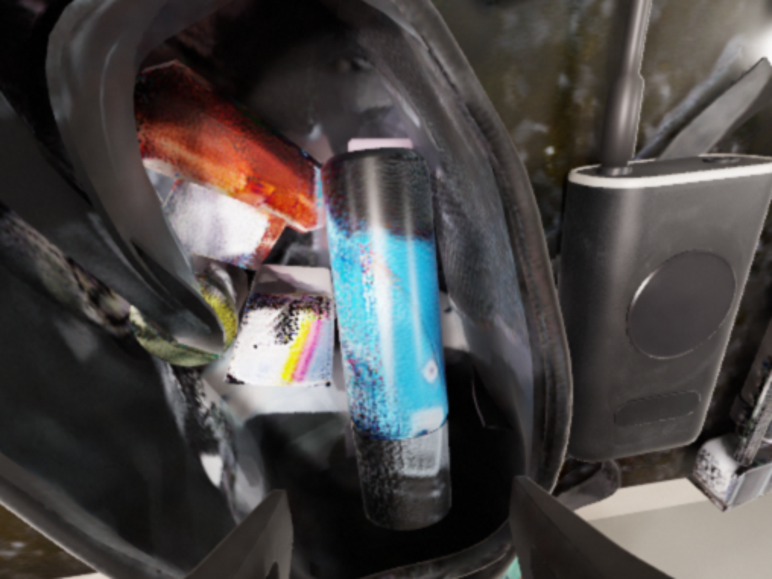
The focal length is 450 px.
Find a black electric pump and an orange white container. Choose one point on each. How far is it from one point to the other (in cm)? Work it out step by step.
Black electric pump: at (654, 368), depth: about 20.1 cm
Orange white container: at (218, 219), depth: about 14.3 cm
Difference in the image plane: about 17.9 cm
Depth difference = 20.1 - 14.3 = 5.8 cm
Straight-line distance = sqrt(difference in the image plane^2 + depth difference^2) = sqrt(17.9^2 + 5.8^2) = 18.8 cm
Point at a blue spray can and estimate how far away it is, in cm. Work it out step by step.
Position in the image: (395, 201)
Edges: (371, 149), (416, 528)
Size in the image = sqrt((416 - 371)^2 + (528 - 149)^2) = 382 px
Physical size: about 11.9 cm
Distance from the camera = focal length * physical size / size in the image = 450 * 11.9 / 382 = 14.0 cm
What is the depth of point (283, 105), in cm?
15.6
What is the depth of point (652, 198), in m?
0.165
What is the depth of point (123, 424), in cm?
13.9
